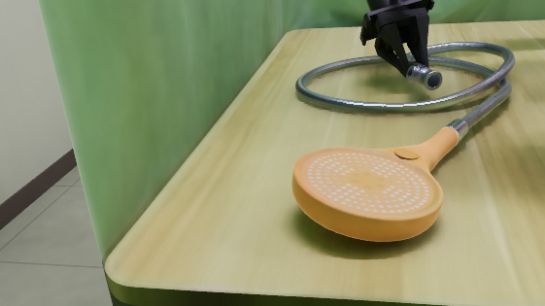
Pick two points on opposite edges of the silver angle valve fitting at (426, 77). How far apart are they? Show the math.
Actual size ≈ 5.0 cm
Opposite edges: (407, 71), (441, 83)
Size in pixels = sqrt((441 - 407)^2 + (83 - 71)^2) = 36 px
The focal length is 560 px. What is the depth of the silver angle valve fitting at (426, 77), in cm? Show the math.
Depth = focal length * actual size / size in pixels = 560 * 5.0 / 36 = 77.8 cm
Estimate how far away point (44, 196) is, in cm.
237.6
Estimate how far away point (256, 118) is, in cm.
77.2
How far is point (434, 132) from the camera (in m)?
0.677
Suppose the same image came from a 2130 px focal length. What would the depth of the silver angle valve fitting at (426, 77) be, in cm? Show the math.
Depth = focal length * actual size / size in pixels = 2130 * 5.0 / 36 = 295.8 cm
